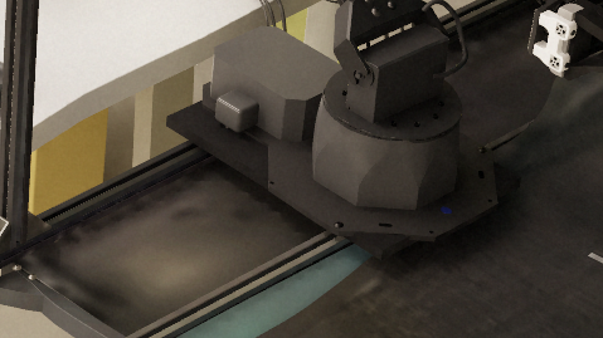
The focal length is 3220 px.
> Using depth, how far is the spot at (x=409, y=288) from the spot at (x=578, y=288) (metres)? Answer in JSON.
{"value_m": 0.15}
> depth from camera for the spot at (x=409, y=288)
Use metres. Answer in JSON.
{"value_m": 2.77}
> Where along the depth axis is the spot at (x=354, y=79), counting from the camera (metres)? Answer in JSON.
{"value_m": 2.78}
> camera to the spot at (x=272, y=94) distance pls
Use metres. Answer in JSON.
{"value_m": 2.88}
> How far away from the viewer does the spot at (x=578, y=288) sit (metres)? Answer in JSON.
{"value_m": 2.80}
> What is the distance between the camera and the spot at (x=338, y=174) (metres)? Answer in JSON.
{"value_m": 2.82}
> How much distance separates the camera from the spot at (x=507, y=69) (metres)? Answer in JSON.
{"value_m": 3.10}
